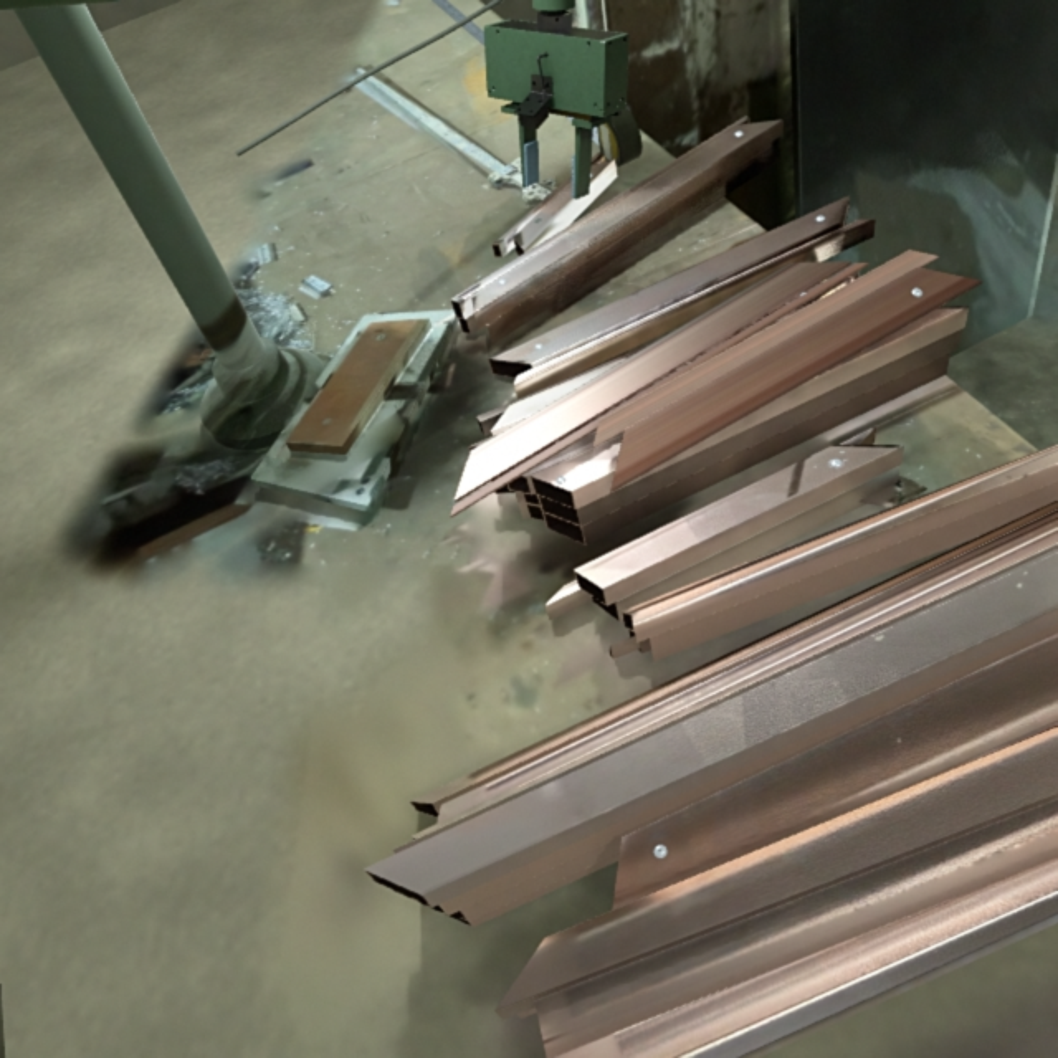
Question: Determine the distance from the long copper profile seen at (x=518, y=280) to the metal profile seen at (x=691, y=713). No need to be exact. Spell it out.
Answer: Twenty-one inches.

Question: So how far away from us is the long copper profile seen at (x=518, y=280) in this picture? No need to be exact. Spell it out.
Answer: Thirty-nine inches.

Question: How long would the long copper profile seen at (x=518, y=280) be if I held it up to a ruler? No need to be exact. Spell it out.
Answer: Seventeen inches.

Question: Let me know whether the long copper profile seen at (x=518, y=280) exceeds 1 inch in width. Answer yes or no.
Answer: Yes.

